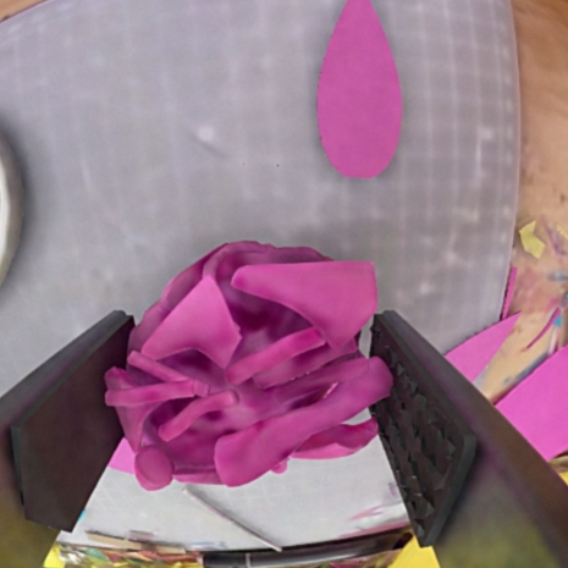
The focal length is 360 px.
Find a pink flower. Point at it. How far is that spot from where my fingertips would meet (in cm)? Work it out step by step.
Where the fingertips would meet: at (251, 359), depth ≈ 8.9 cm
Pink flower: at (194, 404), depth ≈ 6.8 cm
Forward = object depth − fingertip depth = 6.8 − 8.9 = -2.1 cm
Right of the fingertips ≈ -1.0 cm
Down from the fingertips ≈ 0.7 cm
Distance = √(forward² + right² + down²) = √((-2.1)² + (-1.0)² + 0.7²) = 2.4 cm
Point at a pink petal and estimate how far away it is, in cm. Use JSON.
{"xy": [370, 112], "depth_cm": 9.2}
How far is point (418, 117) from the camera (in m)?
0.096
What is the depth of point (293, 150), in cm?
9.9
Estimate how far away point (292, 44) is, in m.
0.084
